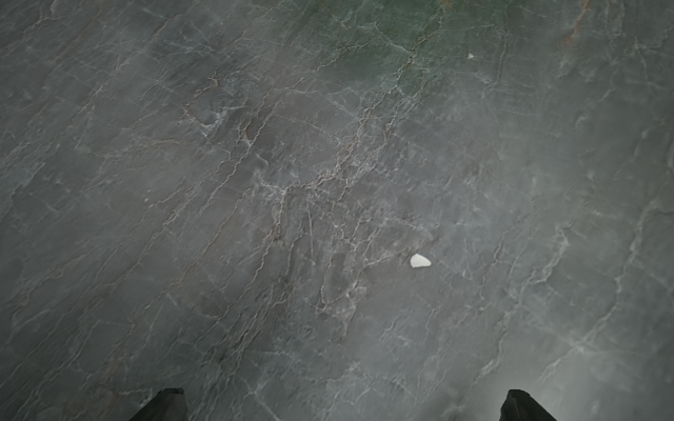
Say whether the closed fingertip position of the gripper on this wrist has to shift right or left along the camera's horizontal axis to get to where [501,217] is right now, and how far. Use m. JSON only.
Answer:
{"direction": "right", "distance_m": 0.106}

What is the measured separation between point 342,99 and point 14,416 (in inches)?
10.80

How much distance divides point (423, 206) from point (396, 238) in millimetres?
28

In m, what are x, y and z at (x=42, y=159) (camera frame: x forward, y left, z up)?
(0.256, 0.203, 0.035)

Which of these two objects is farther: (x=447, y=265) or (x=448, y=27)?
(x=448, y=27)

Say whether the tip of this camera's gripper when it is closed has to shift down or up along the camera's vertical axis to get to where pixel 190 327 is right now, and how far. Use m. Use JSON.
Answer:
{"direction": "down", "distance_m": 0.020}

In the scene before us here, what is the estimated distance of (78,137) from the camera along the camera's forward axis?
10.27 inches

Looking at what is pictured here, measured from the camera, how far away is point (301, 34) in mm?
289

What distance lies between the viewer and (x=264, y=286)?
0.227m

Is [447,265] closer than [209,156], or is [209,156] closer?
[447,265]

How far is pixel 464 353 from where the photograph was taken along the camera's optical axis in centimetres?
21.4

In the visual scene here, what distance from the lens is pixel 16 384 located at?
0.210 m

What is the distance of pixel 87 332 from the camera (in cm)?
21.9

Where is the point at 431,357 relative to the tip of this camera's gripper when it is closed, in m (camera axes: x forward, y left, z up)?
(0.124, -0.053, -0.035)

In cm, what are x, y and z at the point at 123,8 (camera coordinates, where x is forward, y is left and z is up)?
(29.9, 17.1, 16.2)

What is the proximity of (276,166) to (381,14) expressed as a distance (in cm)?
15.4

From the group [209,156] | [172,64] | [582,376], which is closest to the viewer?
[582,376]

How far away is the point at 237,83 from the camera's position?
0.275m

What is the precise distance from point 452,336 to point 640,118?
0.208 metres

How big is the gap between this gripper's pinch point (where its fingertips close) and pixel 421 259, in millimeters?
152

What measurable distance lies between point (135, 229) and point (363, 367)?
167 millimetres

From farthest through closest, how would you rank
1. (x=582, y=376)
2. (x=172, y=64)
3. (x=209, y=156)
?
(x=172, y=64), (x=209, y=156), (x=582, y=376)

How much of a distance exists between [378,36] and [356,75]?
40mm

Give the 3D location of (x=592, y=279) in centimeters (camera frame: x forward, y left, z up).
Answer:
(22.8, -15.7, -4.2)

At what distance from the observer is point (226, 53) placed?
28.4cm

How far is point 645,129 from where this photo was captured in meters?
0.260

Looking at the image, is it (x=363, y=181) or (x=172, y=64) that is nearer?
(x=363, y=181)
